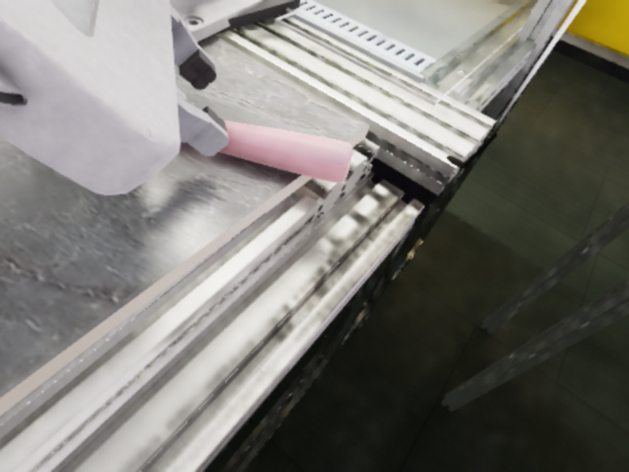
[request] How much distance separates the camera from the surface at (x=41, y=133)?
[reply] 4.6 in, roughly.
[request] How much larger is the depth of the surface at (x=482, y=256) than that of the surface at (x=123, y=24)?
[reply] 45.5 in more distance.
[request] Quick one: depth of the surface at (x=254, y=434)?
[reply] Roughly 27.2 in from the viewpoint.
[request] Along the optical axis, what's the offset from the surface at (x=88, y=117) to the surface at (x=397, y=89)?
[reply] The surface at (x=397, y=89) sits 8.9 in further back.
[request] The surface at (x=101, y=188) — depth?
[reply] Its depth is about 5.4 in.
[request] Estimate the true distance between the surface at (x=254, y=434) and the surface at (x=101, y=188).
[reply] Just about 26.4 in.
